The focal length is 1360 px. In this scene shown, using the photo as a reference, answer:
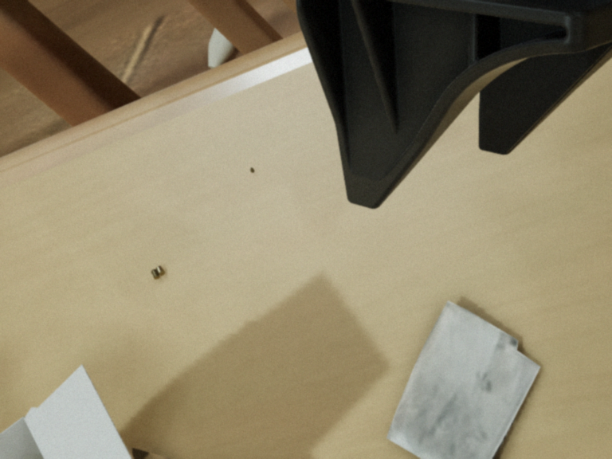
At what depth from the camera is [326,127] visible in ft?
2.172

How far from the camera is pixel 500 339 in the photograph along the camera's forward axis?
577 mm

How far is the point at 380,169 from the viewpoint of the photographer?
425mm

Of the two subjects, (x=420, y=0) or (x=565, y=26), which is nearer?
(x=565, y=26)

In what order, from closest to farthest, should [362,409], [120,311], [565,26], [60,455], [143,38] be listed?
[565,26]
[60,455]
[362,409]
[120,311]
[143,38]

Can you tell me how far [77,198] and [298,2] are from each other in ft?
1.157

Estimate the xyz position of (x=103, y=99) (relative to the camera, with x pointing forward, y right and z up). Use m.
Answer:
(0.865, -0.129, 0.083)

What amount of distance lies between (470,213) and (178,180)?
0.167 metres

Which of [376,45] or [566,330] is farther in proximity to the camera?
[566,330]

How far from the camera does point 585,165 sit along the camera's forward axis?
1.927ft

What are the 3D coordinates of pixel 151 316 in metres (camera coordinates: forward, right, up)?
(0.679, -0.078, -0.044)

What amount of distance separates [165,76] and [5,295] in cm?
106.7

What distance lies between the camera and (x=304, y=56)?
2.240 feet

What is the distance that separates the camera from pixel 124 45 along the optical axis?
1.826 meters

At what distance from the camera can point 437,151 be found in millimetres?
627

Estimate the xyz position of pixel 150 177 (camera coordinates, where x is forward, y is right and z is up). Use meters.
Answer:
(0.708, -0.081, 0.027)

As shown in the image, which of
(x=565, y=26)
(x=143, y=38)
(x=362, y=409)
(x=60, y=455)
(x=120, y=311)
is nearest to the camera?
(x=565, y=26)

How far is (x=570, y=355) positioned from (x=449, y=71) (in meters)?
0.210

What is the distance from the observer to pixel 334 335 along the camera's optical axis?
0.623m

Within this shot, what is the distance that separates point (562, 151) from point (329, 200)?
11.6 cm

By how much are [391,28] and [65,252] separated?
362 mm

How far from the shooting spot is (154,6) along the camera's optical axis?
5.975 ft

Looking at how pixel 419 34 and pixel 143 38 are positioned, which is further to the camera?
pixel 143 38
